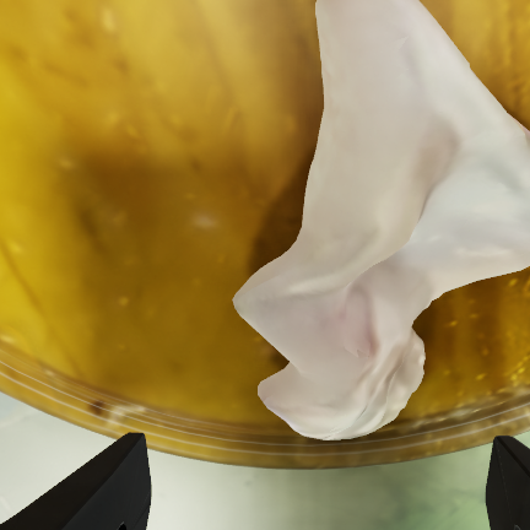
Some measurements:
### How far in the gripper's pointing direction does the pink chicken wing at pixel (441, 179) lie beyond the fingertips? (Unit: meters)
0.035

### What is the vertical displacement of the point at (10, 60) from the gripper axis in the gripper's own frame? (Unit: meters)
up: 0.058

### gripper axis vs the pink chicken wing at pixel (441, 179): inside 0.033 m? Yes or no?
No.

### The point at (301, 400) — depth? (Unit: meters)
0.150

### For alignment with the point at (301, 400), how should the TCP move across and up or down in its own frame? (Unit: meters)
left: 0.004 and down: 0.014

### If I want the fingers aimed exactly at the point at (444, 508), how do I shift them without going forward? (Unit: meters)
right: 0.045 and down: 0.095

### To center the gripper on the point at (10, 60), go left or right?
left

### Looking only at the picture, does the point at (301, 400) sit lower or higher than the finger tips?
Higher.

